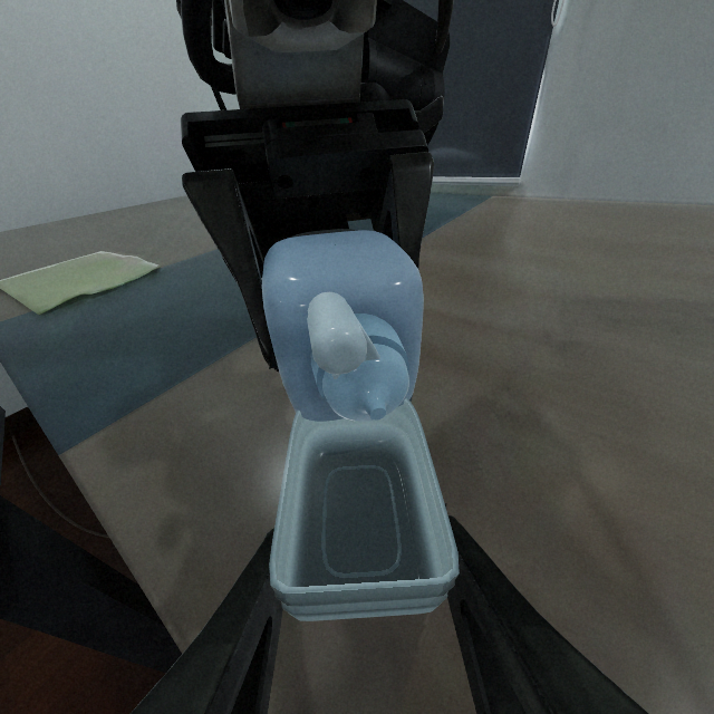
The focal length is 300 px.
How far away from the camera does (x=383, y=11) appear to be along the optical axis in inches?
6.65

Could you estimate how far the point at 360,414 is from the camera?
0.280 ft

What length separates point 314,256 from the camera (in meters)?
0.100

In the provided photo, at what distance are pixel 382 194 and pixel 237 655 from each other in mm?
162

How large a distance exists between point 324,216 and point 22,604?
17.97 inches

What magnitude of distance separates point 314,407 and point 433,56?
235 mm

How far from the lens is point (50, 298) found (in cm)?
52.6

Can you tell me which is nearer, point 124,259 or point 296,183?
point 296,183

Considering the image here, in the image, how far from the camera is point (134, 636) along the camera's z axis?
0.404m

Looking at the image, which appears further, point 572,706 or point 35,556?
point 35,556

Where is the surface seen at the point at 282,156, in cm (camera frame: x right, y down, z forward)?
(-2.9, -7.9, 11.7)

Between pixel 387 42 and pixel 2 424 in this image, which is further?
pixel 2 424

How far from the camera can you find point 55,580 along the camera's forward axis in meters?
0.299

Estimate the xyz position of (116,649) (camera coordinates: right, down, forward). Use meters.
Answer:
(-0.317, 0.387, 0.391)

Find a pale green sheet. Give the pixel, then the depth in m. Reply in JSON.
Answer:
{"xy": [36, 282], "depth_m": 0.599}

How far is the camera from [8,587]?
0.272 meters

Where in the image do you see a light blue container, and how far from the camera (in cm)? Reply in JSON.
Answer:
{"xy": [367, 312], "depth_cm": 9.2}

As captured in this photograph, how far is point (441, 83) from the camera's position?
0.643 ft

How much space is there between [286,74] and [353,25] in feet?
0.130
